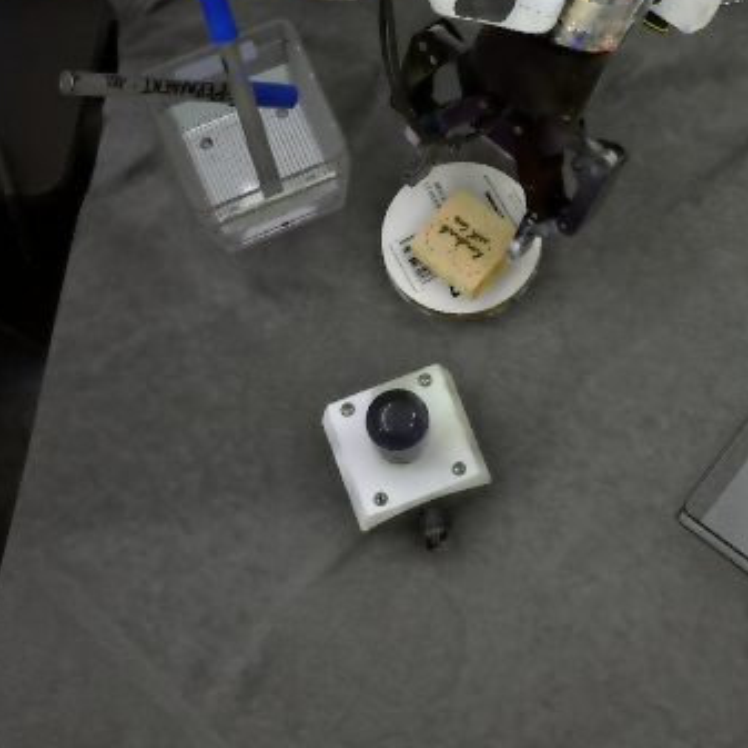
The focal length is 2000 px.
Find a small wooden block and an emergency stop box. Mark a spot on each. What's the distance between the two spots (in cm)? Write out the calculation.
Small wooden block: pixel (476, 238), depth ≈ 122.3 cm
Emergency stop box: pixel (387, 478), depth ≈ 115.8 cm
Gap across the image ≈ 14.6 cm
Depth gap = 122.3 − 115.8 = 6.5 cm
Straight-line distance = √(gap across the image² + depth gap²) = √(14.6² + 6.5²) = 16.0 cm
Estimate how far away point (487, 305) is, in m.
1.234
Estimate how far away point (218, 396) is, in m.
1.228
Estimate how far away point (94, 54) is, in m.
1.307
